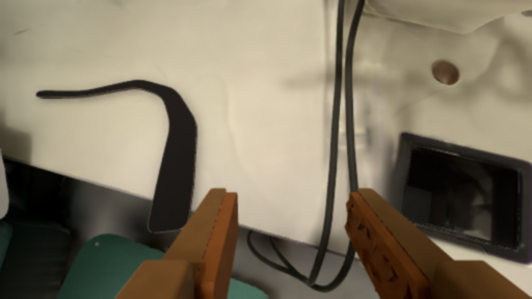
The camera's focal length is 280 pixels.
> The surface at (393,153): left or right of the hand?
Right.
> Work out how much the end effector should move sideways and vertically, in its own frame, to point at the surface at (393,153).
8.3cm to the right; 1.7cm down.
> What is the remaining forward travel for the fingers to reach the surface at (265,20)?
18.3cm.
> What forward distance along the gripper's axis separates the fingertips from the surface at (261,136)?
13.0cm.
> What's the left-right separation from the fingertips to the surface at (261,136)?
1.0cm to the left.
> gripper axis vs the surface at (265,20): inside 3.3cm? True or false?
False.
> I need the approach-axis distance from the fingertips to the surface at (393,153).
12.1cm.
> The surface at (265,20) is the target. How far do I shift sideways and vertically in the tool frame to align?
0.7cm to the left; 8.1cm up.
